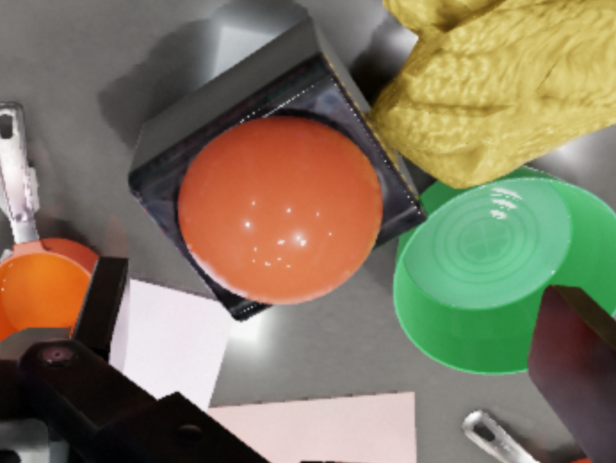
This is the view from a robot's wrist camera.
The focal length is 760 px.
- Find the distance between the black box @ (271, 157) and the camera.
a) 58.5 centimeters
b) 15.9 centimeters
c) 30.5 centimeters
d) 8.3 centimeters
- c)
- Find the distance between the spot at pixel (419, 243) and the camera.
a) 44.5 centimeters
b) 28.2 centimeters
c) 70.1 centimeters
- a)
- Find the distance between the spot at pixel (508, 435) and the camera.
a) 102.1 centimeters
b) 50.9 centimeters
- b)
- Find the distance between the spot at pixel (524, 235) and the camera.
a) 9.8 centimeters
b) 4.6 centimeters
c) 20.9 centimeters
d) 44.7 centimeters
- d)
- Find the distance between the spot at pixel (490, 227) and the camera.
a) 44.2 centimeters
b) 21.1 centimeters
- a)
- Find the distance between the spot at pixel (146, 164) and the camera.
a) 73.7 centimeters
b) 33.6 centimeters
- b)
